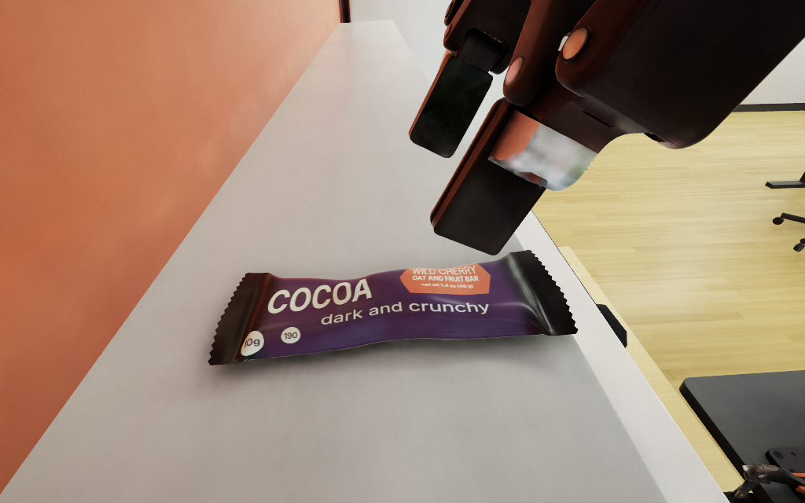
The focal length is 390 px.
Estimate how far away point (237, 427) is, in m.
0.134
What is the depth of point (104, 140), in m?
0.172
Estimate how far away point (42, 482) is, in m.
0.122
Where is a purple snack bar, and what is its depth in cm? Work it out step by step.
Location: (382, 311)
Opposite edges: (220, 320), (560, 290)
Span in pixels = sqrt((560 - 220)**2 + (320 - 290)**2) = 341 px
True span ~ 14.4 cm
Depth = focal length * true span / span in pixels = 390 * 14.4 / 341 = 16.5 cm
